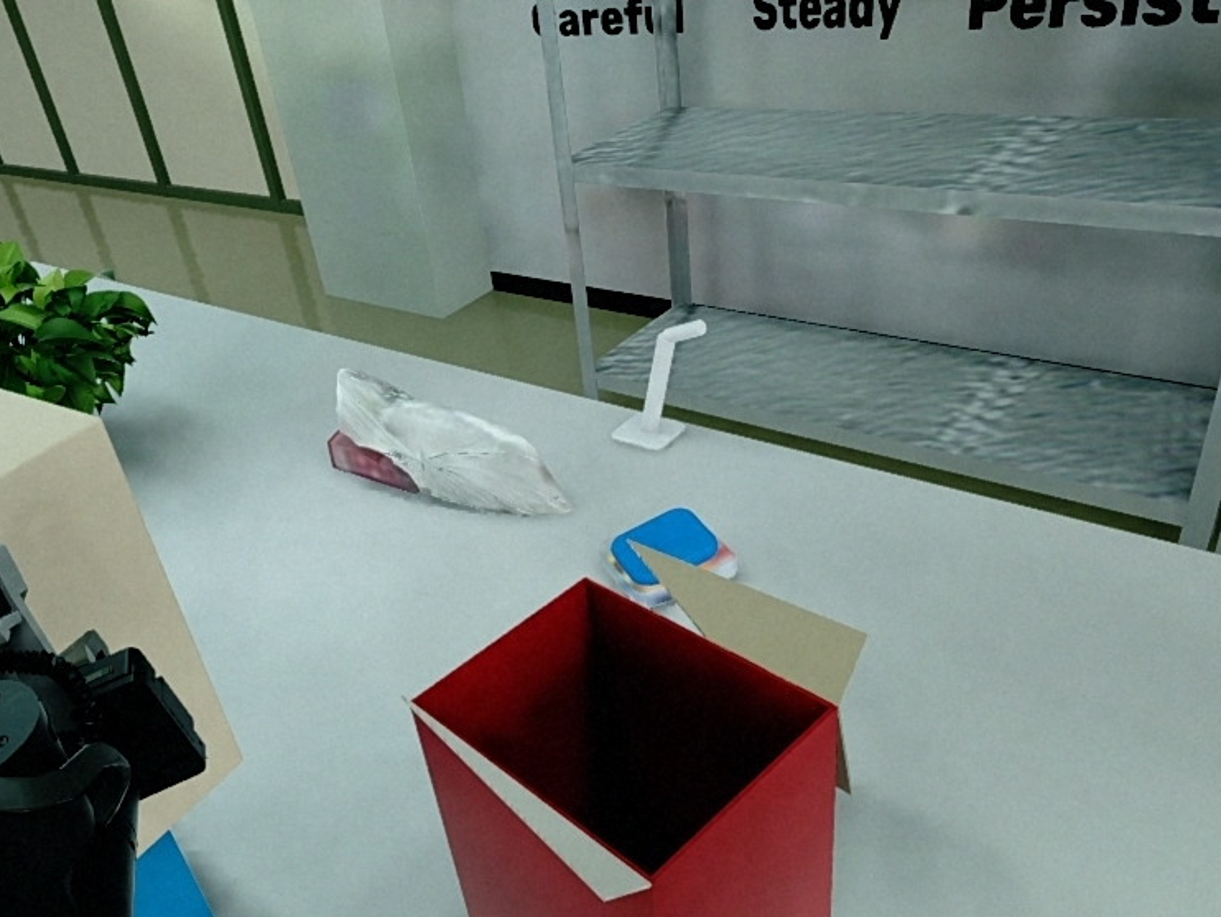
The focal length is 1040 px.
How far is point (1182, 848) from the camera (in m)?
0.762
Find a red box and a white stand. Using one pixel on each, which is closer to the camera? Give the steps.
Red box: at (682, 901), depth ≈ 54.4 cm
White stand: at (642, 432), depth ≈ 136.7 cm
Compare the depths: 54.4 < 136.7
Closer: red box
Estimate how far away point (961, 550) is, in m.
1.077
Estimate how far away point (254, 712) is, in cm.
106.0
